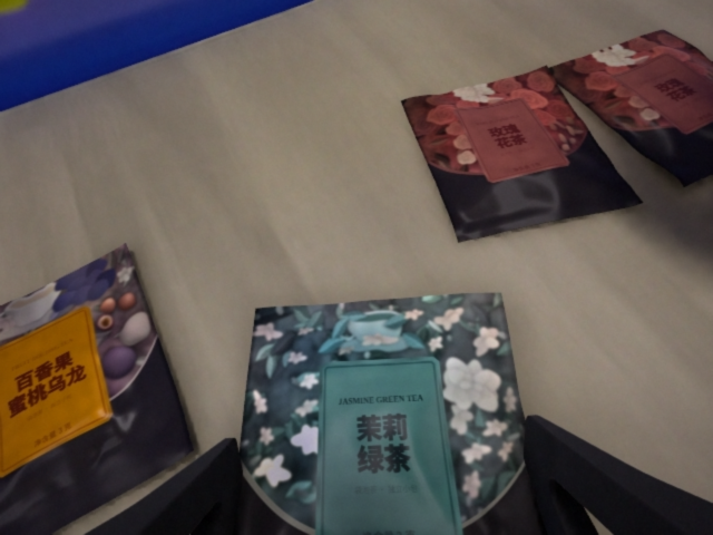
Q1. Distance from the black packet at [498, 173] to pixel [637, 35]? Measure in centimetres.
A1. approx 14 cm

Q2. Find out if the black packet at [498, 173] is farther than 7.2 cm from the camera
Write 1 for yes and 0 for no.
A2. 1

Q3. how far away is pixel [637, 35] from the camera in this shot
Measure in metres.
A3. Maybe 0.23 m.

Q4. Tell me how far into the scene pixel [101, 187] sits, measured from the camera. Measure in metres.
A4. 0.19 m from the camera.

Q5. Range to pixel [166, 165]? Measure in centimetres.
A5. 20 cm from the camera.

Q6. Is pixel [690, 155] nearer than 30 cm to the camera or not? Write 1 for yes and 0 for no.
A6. 1

